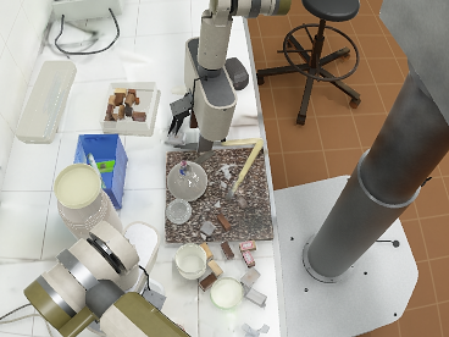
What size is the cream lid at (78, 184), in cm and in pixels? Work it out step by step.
Real size ≈ 8.3 cm
Edge pixels: (56, 196), (98, 175)
Apparent size = √((98 − 56)² + (196 − 175)²) = 47 px
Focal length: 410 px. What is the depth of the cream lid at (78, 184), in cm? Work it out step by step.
Depth = focal length × real size ÷ apparent size = 410 × 8.3 ÷ 47 = 72.4 cm
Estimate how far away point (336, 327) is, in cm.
111.6
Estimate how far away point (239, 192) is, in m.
0.794
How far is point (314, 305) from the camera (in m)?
1.169
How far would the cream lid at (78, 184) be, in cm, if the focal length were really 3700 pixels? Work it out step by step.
Depth = focal length × real size ÷ apparent size = 3700 × 8.3 ÷ 47 = 653.4 cm
